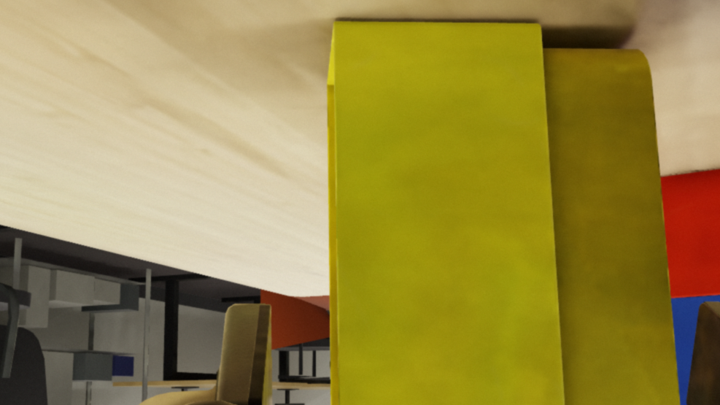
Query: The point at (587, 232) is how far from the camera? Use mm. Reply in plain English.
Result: Around 156 mm.
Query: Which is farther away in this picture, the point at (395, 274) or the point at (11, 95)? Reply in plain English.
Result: The point at (11, 95), by depth.
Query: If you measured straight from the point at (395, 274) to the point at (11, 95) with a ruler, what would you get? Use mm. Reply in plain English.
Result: I'd say 102 mm.
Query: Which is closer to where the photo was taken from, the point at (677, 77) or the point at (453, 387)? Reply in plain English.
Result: Should be the point at (453, 387).
